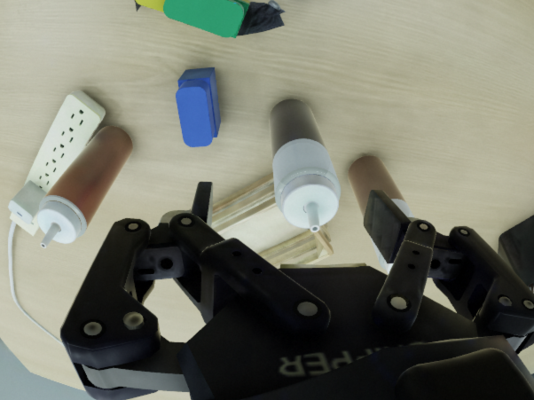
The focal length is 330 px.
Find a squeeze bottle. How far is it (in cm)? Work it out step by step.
Location: (307, 145)
Edges: (272, 157), (325, 146)
Size in pixels = √((325 - 272)² + (157 - 146)²) = 54 px
Actual size ≈ 4.4 cm
Distance from the camera = focal length · actual size / size in pixels = 330 · 4.4 / 54 = 26.9 cm
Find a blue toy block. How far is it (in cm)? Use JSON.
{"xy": [202, 131], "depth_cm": 29.9}
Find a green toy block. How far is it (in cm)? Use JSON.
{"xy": [199, 2], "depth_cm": 22.3}
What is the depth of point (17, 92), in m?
0.35
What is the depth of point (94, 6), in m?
0.30
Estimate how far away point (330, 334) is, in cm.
6.8
